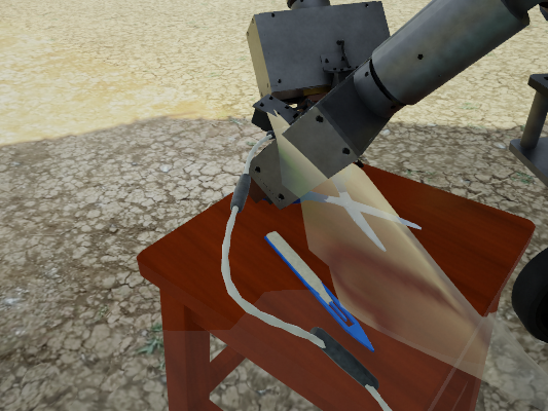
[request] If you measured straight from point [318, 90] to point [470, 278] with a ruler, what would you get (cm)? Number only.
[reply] 23.3
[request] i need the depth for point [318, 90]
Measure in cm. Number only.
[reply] 49.0
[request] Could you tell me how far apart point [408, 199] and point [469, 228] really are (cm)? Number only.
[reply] 6.4
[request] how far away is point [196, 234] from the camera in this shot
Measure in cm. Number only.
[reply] 43.4
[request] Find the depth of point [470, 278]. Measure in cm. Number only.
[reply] 38.2
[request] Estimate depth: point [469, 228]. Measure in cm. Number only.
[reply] 43.5
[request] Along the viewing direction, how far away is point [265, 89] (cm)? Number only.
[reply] 49.1
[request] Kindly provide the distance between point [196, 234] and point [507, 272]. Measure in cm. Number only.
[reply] 26.3
